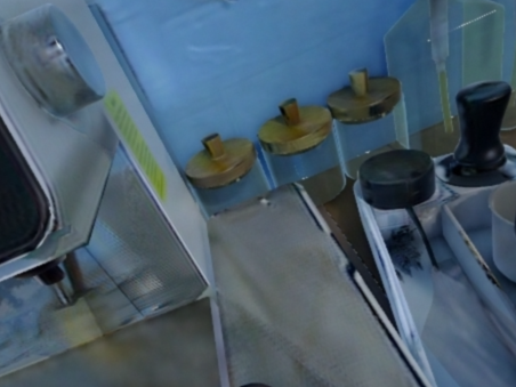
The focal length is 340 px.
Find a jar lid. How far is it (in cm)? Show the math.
Location: (212, 164)
Edge pixels: (186, 174), (252, 141)
Apparent size = sqrt((252 - 186)**2 + (174 - 141)**2) = 74 px
Physical size ~ 9.1 cm
Distance from the camera = focal length * physical size / apparent size = 340 * 9.1 / 74 = 41.8 cm
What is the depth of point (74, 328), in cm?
31.9
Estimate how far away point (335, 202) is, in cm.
44.2
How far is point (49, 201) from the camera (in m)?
0.125
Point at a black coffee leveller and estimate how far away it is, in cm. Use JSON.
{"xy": [392, 190], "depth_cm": 31.0}
